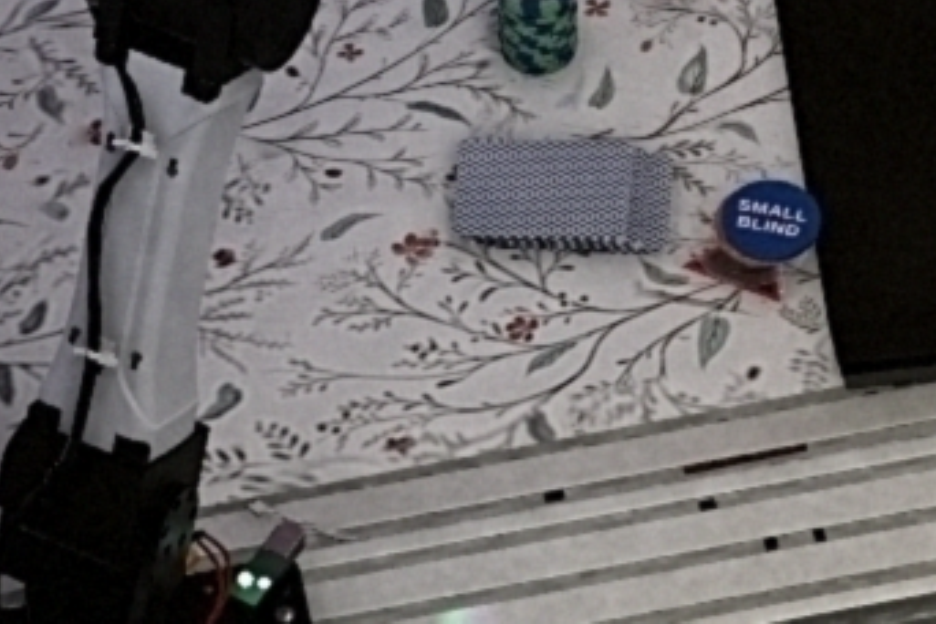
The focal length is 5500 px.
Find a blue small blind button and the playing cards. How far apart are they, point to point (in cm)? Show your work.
Blue small blind button: at (784, 228), depth ≈ 275.3 cm
Playing cards: at (559, 192), depth ≈ 280.2 cm
Difference in the image plane ≈ 11.3 cm
Depth difference = 280.2 − 275.3 = 4.9 cm
Straight-line distance = √(difference in the image plane² + depth difference²) = √(11.3² + 4.9²) = 12.3 cm
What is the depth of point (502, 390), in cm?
273.5
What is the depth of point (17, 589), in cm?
267.1
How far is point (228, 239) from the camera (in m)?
2.806
